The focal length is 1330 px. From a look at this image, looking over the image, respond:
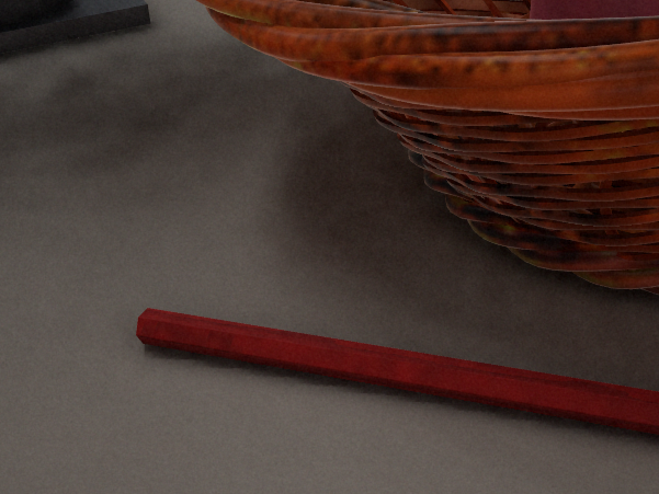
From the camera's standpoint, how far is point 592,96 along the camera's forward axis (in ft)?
0.771

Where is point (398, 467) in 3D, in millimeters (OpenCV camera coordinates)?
(14, 43, 260)

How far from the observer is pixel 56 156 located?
0.407m

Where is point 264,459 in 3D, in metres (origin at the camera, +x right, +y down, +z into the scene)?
(-0.013, 0.043, 0.266)

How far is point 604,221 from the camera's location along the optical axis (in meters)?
0.288

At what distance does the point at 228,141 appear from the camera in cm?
40.5

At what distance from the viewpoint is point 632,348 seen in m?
0.289

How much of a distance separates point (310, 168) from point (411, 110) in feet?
0.307

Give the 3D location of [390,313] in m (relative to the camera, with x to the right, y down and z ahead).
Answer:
(0.014, 0.016, 0.310)

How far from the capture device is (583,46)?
0.241 metres

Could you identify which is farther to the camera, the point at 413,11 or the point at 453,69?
the point at 413,11

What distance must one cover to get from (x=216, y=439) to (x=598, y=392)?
7.8 cm

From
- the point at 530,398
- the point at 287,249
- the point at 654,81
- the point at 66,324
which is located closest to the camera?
the point at 654,81

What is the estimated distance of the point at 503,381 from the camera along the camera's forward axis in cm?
27.0

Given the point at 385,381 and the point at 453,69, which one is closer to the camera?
the point at 453,69

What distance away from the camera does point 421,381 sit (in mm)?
277

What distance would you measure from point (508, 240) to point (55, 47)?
0.781 ft

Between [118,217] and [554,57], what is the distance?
0.165m

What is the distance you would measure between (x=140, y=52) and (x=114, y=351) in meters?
0.201

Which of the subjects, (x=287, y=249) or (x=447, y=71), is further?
(x=287, y=249)

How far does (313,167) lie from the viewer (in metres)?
0.384

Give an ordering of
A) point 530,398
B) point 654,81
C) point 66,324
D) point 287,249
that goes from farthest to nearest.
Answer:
point 287,249, point 66,324, point 530,398, point 654,81

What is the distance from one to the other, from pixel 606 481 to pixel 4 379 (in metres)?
0.136
